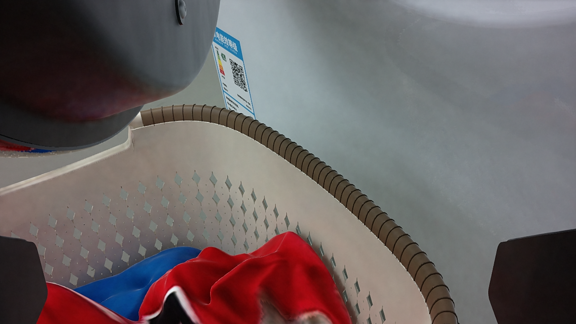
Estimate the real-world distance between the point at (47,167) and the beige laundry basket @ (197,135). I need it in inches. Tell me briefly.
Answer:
Around 12.6 inches.
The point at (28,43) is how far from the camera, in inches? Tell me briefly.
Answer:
5.1 inches, roughly.
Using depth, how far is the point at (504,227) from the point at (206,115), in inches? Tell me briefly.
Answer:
Looks like 8.0 inches.
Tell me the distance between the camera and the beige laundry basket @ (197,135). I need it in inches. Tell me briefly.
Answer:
The camera is 17.7 inches from the beige laundry basket @ (197,135).
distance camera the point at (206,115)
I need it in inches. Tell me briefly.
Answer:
That's 17.4 inches.
